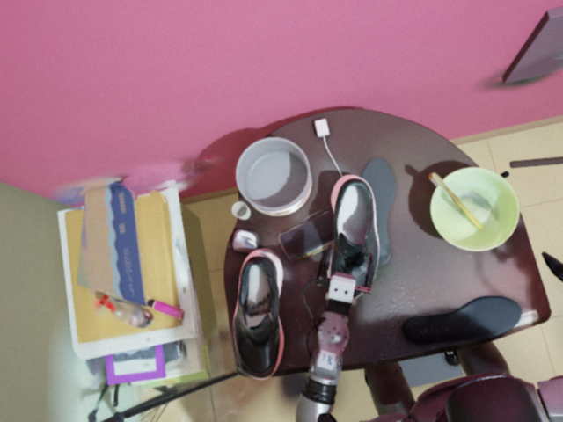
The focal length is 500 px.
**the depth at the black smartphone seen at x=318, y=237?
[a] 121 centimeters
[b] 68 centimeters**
[a]

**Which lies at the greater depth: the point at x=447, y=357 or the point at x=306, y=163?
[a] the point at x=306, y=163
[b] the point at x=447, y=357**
[b]

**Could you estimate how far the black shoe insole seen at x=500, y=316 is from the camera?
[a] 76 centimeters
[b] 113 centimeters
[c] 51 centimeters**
[b]

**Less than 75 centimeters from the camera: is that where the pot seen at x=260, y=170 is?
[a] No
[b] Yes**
[a]

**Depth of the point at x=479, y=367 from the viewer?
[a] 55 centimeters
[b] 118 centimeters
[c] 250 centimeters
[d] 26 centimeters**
[b]

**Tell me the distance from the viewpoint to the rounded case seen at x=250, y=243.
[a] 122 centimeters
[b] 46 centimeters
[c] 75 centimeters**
[a]

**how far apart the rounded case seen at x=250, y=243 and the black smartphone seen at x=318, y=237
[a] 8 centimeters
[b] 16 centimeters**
[b]

